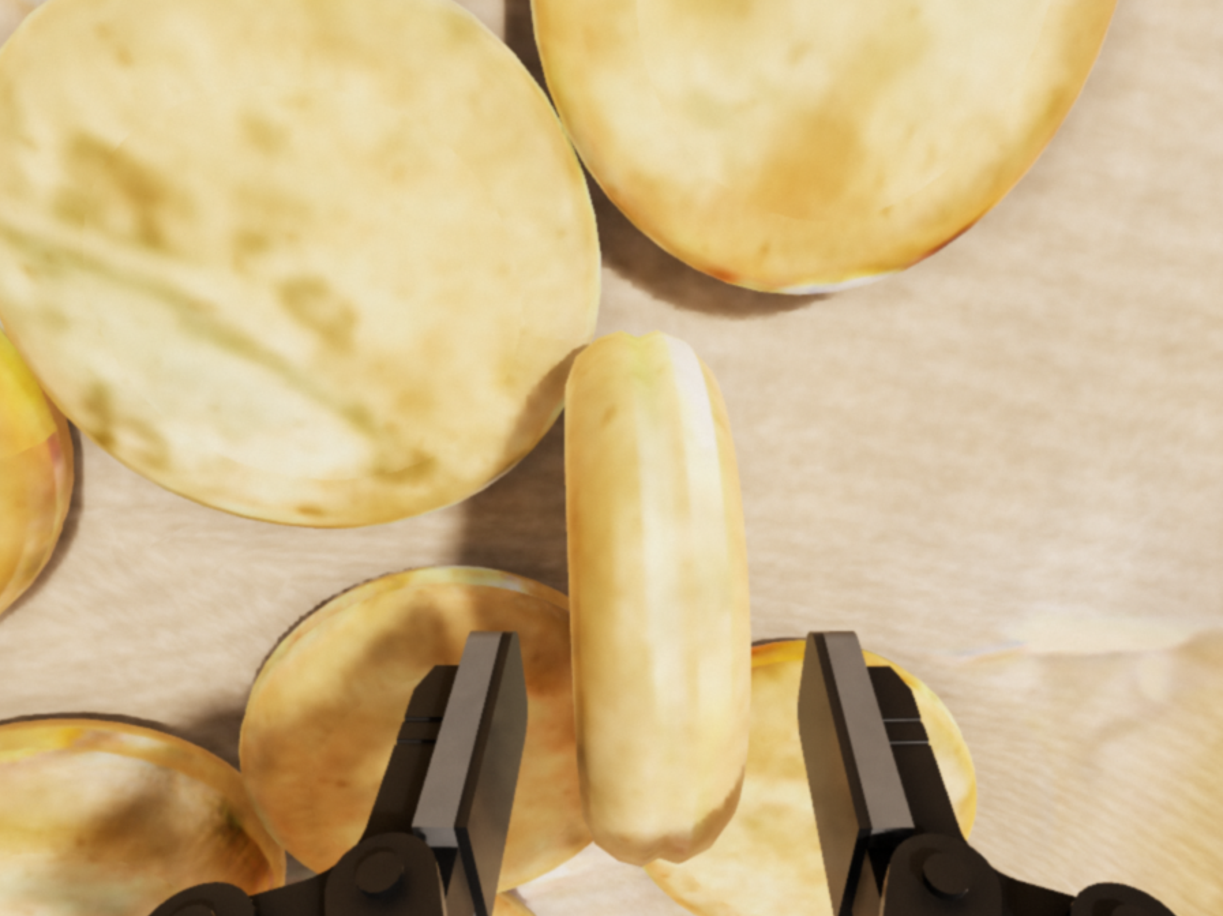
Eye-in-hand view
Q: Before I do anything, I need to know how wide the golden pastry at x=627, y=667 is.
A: approximately 2.5 cm
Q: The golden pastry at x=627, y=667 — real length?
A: approximately 8.3 cm
